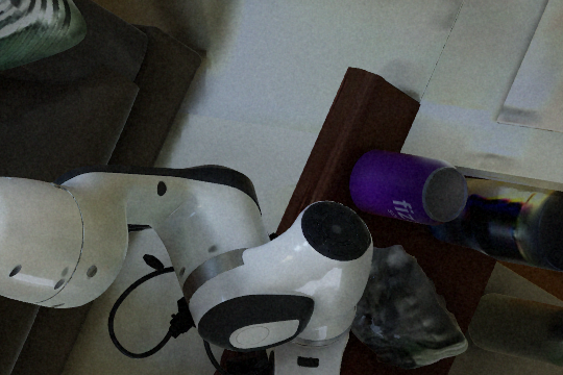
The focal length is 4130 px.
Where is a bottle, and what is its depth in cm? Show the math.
Position in the image: (535, 334)
Edge pixels: (535, 361), (548, 304)
Size in pixels = sqrt((548 - 535)^2 + (361 - 304)^2) = 58 px
Actual size: about 6.4 cm
Distance from the camera = focal length * actual size / size in pixels = 4130 * 6.4 / 58 = 455.7 cm
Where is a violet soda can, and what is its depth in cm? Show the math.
Position in the image: (416, 190)
Edge pixels: (350, 177), (467, 197)
Size in pixels = sqrt((467 - 350)^2 + (197 - 177)^2) = 119 px
Actual size: about 12.6 cm
Distance from the camera = focal length * actual size / size in pixels = 4130 * 12.6 / 119 = 437.3 cm
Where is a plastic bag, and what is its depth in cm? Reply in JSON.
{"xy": [404, 335], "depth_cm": 421.7}
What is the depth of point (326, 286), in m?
3.88
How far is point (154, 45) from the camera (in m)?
4.51
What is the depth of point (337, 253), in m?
3.86
